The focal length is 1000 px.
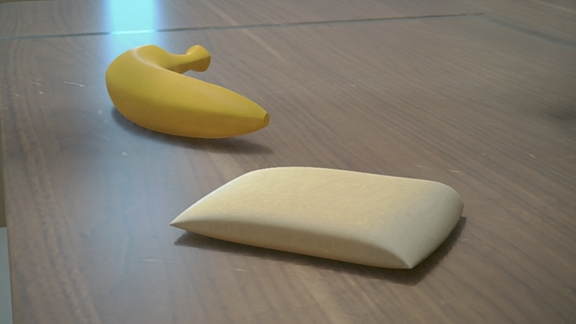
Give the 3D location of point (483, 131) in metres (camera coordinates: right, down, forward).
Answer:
(0.115, -0.018, 0.586)

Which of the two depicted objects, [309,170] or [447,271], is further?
[309,170]

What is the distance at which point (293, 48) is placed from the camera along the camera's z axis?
0.824m

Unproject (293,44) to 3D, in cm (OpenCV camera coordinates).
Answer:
(0.5, -9.9, 84.0)

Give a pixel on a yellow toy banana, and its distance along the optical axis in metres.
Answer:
[169, 110], 0.554 metres

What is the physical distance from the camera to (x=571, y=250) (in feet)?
1.363

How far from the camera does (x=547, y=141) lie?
0.566 metres

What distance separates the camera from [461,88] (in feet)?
2.259

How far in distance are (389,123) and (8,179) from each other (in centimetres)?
22.8

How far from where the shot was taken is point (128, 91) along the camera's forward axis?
577 millimetres

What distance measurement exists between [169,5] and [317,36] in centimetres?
23.0

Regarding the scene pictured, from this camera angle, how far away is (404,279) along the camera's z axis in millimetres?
388

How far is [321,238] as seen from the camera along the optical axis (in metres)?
0.396

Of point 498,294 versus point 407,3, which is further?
point 407,3

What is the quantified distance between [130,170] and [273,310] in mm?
179

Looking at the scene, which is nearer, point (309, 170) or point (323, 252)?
point (323, 252)

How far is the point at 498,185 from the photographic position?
1.620 ft

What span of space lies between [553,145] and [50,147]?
28.1 cm
